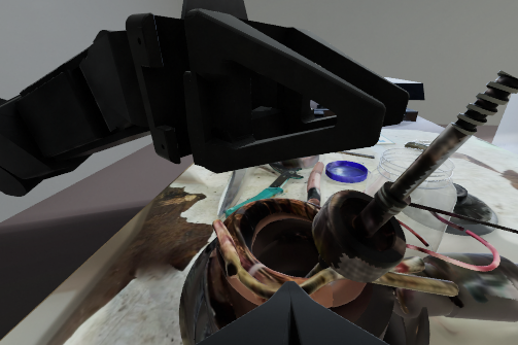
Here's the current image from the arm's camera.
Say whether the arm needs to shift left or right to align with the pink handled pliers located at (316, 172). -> Right
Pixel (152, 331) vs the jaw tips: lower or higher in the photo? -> Lower
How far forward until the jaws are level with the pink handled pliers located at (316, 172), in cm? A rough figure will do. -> 29 centimeters
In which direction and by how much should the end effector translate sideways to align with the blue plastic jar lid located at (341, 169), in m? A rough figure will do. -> Right 0.10 meters
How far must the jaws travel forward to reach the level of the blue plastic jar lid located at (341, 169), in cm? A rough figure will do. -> 34 centimeters
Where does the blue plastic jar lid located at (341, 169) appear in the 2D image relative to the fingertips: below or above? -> Above
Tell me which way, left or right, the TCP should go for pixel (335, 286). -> Right
